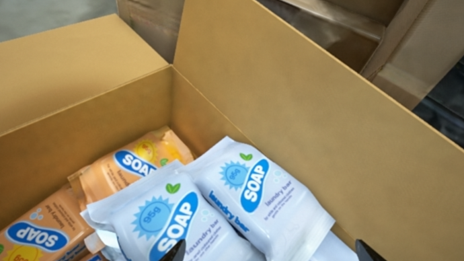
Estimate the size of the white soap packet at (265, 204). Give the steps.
Real span ≈ 14.3 cm
Edges: (211, 148), (312, 254)
Span in the image = √((312 − 211)² + (254 − 148)²) = 146 px
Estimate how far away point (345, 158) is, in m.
0.252
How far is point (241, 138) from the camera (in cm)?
33.0
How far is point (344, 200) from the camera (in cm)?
26.7
